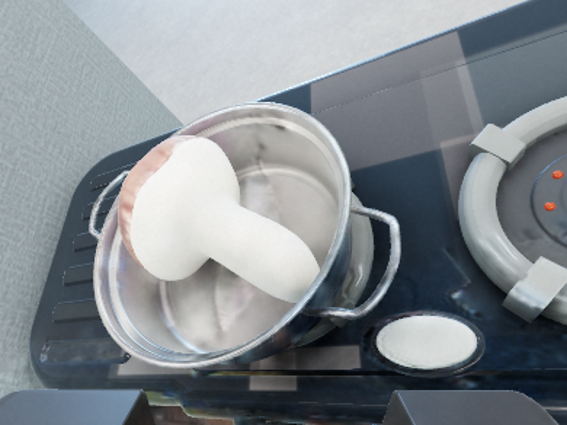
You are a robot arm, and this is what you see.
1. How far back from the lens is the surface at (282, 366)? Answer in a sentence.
Measured from the camera, the surface at (282, 366) is 0.122 meters away.
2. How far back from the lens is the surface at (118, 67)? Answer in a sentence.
Measured from the camera, the surface at (118, 67) is 0.345 meters away.
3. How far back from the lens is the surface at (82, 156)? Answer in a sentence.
Measured from the camera, the surface at (82, 156) is 0.282 meters away.
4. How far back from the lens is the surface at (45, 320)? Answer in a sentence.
Measured from the camera, the surface at (45, 320) is 0.198 meters away.
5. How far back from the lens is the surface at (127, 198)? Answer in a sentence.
Measured from the camera, the surface at (127, 198) is 0.116 meters away.
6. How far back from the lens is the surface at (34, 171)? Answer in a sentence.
Measured from the camera, the surface at (34, 171) is 0.243 meters away.
